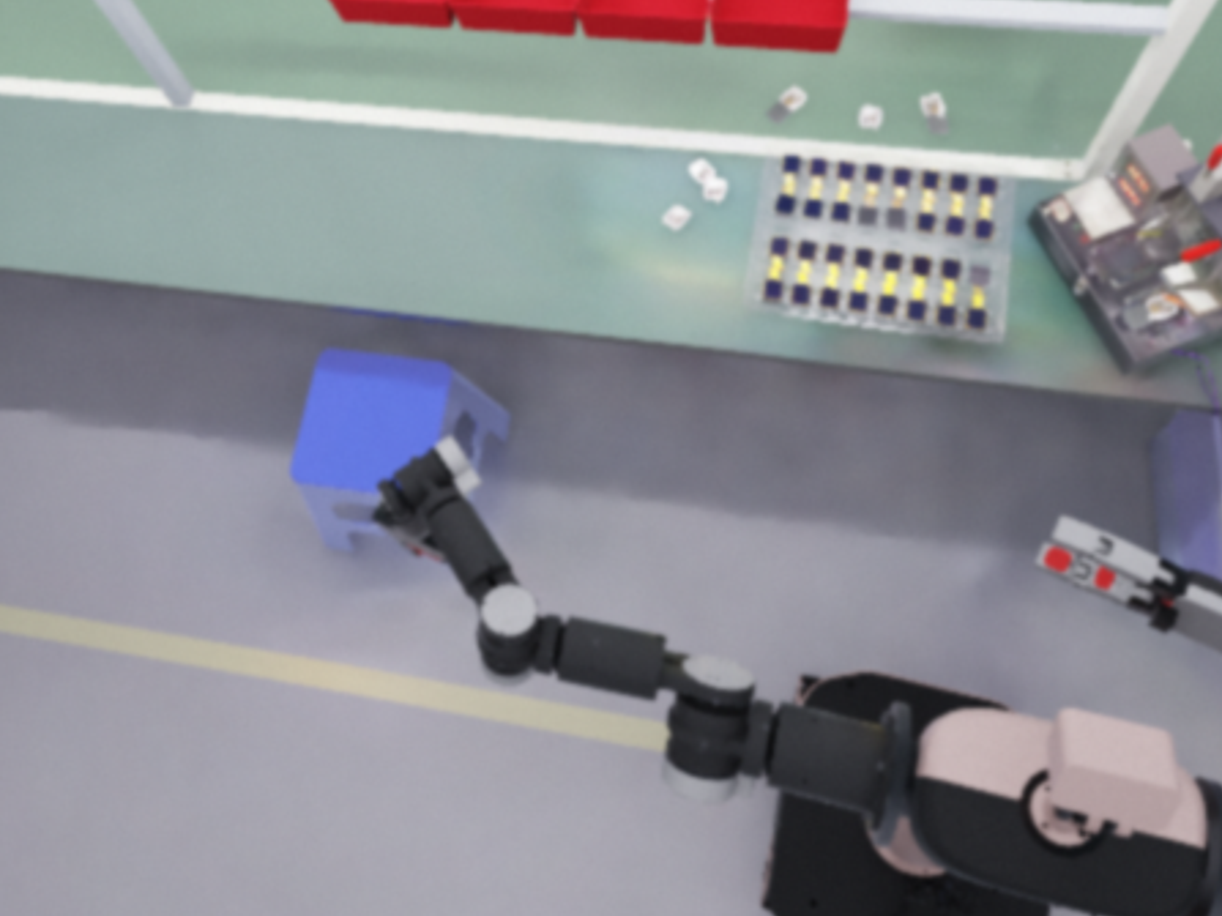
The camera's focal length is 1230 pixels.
Any idea how far the clear plastic tray at pixel (977, 280) is from the grey test fixture at pixel (1114, 231)? In metres, please.
0.23
I'm wondering whether the clear plastic tray at pixel (977, 280) is less wide than 0.3 m. (Y/N)
N
